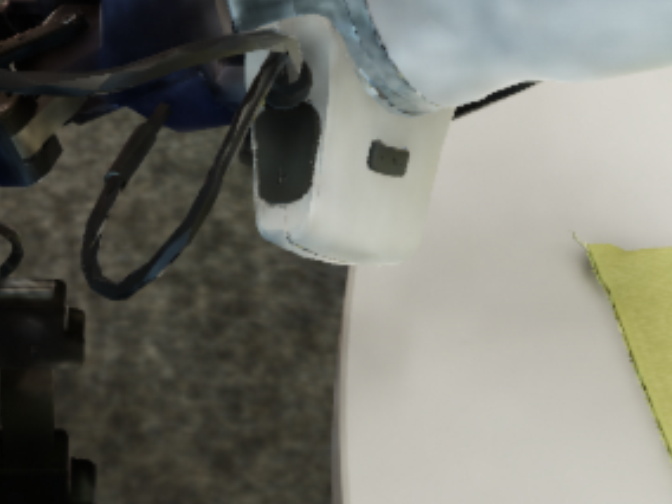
(1) Does the spot at pixel (460, 95) or the spot at pixel (173, 493) sit farther from the camera?
Solution: The spot at pixel (173, 493).
(2) Tell me the distance between the camera and the spot at pixel (580, 230).
Solution: About 29.9 in.
(3) Which of the spot at pixel (566, 159) or the spot at pixel (498, 436) is the shorter distance from the camera?
Solution: The spot at pixel (498, 436).
(4) I'd like the distance from the camera to the spot at pixel (483, 88).
Solution: About 21.6 in.
(5) What's the camera's distance to the spot at pixel (24, 121)?
Solution: About 22.8 in.
